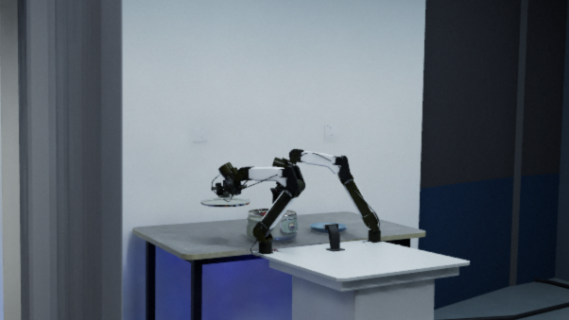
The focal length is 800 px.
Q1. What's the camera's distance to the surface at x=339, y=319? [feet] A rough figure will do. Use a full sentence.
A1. Seen from the camera, the surface at x=339, y=319 lies at a depth of 11 feet.

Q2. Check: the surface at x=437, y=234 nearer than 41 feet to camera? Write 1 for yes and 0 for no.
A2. 1

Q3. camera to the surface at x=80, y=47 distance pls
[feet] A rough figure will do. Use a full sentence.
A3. Looking through the camera, the surface at x=80, y=47 is about 8 feet away.

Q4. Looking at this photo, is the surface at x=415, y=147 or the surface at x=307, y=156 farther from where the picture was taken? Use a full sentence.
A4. Of the two, the surface at x=415, y=147 and the surface at x=307, y=156, the farther is the surface at x=415, y=147.

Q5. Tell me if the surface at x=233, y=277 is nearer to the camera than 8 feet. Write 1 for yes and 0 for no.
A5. 0

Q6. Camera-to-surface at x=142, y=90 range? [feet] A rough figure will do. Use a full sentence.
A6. Measured from the camera, the surface at x=142, y=90 is 14 feet away.

